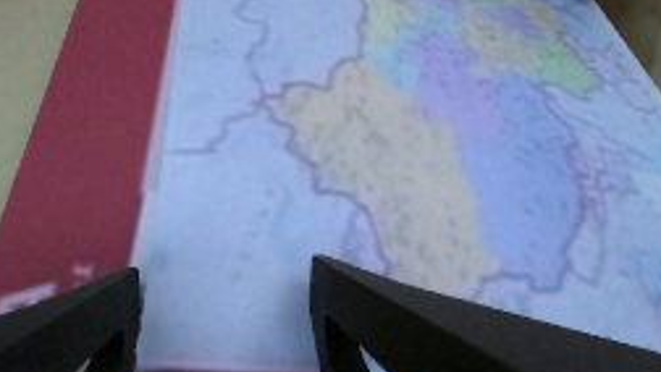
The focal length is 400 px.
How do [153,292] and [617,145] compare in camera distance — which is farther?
[617,145]

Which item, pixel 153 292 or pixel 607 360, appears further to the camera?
pixel 153 292

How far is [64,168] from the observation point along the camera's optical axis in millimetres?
93

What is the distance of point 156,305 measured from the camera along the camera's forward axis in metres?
0.09

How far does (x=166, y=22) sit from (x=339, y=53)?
0.220 ft

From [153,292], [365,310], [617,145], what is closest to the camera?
[365,310]

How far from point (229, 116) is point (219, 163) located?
0.02 m

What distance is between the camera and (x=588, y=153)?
0.18 metres

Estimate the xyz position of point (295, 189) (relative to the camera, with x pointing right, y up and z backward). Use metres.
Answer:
(-0.014, 0.000, -0.120)

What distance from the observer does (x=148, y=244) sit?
0.314 feet

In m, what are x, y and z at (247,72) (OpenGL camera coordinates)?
(-0.032, 0.041, -0.134)

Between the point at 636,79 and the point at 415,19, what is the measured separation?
111 millimetres

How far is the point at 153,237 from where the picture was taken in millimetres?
95

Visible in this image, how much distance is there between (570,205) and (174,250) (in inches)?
5.38

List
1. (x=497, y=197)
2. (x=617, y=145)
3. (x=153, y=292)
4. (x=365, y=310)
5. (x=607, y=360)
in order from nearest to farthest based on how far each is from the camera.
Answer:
(x=607, y=360) → (x=365, y=310) → (x=153, y=292) → (x=497, y=197) → (x=617, y=145)

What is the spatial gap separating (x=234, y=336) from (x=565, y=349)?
0.07m

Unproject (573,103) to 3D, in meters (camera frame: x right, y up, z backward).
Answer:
(0.093, 0.037, -0.199)

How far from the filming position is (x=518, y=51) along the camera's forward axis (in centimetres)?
20.4

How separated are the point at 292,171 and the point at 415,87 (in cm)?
6.8

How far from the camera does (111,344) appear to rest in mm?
73

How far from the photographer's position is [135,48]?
12.0 centimetres

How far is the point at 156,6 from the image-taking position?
0.13 m

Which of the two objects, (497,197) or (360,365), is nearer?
(360,365)
